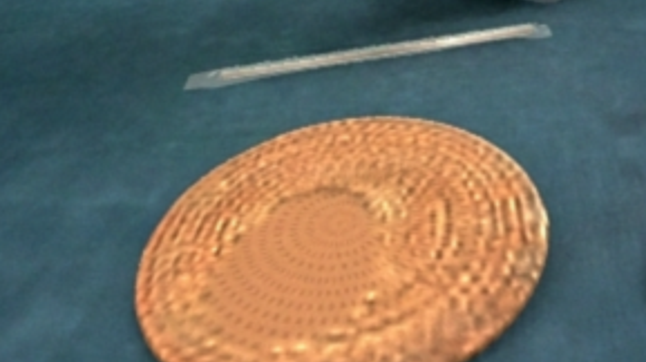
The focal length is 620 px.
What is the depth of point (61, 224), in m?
0.27
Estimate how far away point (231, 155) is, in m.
0.30
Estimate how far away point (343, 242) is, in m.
0.23
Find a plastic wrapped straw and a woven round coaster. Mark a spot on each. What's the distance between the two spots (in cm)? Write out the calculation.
Plastic wrapped straw: pixel (367, 54), depth ≈ 35.8 cm
Woven round coaster: pixel (396, 289), depth ≈ 20.8 cm
Difference in the image plane ≈ 11.5 cm
Depth difference = 35.8 − 20.8 = 15.0 cm
Distance = √(difference in the image plane² + depth difference²) = √(11.5² + 15.0²) = 18.9 cm
